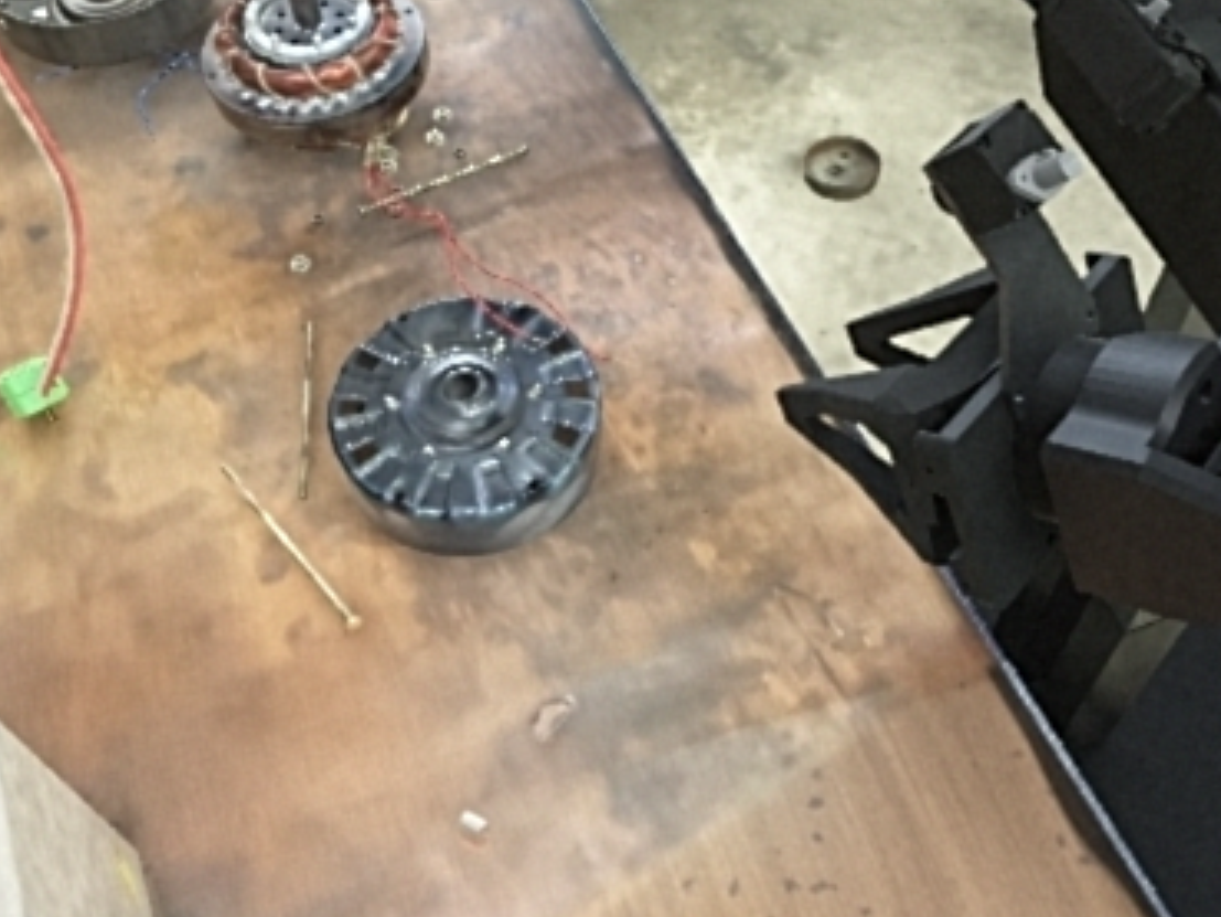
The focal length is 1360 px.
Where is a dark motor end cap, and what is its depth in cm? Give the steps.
Position in the image: (445, 458)
Endpoints: (327, 425), (602, 425)
Size in pixels = 602 − 327 = 275 px
Real size ≈ 13.9 cm
Depth = focal length × real size ÷ size in pixels = 1360 × 13.9 ÷ 275 = 68.7 cm
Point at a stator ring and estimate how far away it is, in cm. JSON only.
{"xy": [365, 91], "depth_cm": 82.7}
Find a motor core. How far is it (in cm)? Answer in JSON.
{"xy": [316, 34], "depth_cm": 83.2}
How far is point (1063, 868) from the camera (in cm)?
63.4
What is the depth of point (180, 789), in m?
0.627
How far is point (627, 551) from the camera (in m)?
0.715
